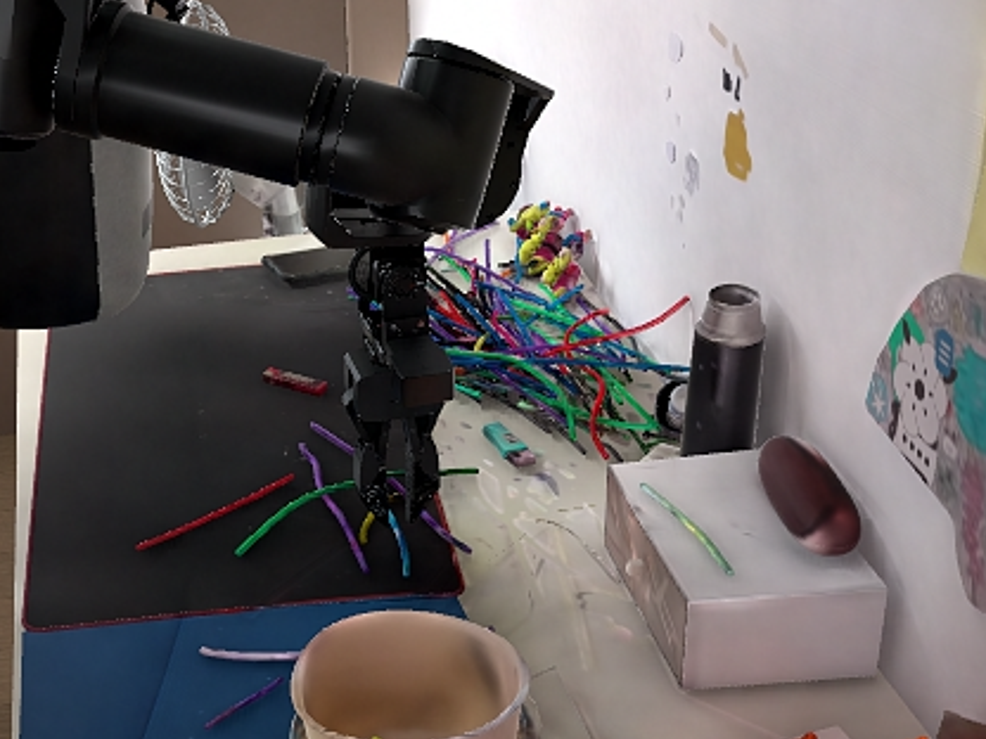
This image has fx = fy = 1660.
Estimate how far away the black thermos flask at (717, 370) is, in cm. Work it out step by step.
Actual size: about 6.2 cm
Edges: (690, 368), (760, 375)
Size in pixels = sqrt((760 - 690)^2 + (375 - 368)^2) = 70 px
Depth = focal length * actual size / size in pixels = 1660 * 6.2 / 70 = 147.0 cm
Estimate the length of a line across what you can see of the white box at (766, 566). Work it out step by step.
Actual size: about 21.4 cm
Edges: (621, 577), (865, 559)
Size in pixels = sqrt((865 - 621)^2 + (577 - 559)^2) = 245 px
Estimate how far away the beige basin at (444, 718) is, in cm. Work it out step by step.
Actual size: about 15.7 cm
Edges: (296, 711), (520, 711)
Size in pixels = 520 - 296 = 224 px
Depth = focal length * actual size / size in pixels = 1660 * 15.7 / 224 = 116.3 cm
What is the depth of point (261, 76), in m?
1.063
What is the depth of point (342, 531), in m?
1.581
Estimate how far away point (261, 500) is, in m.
1.639
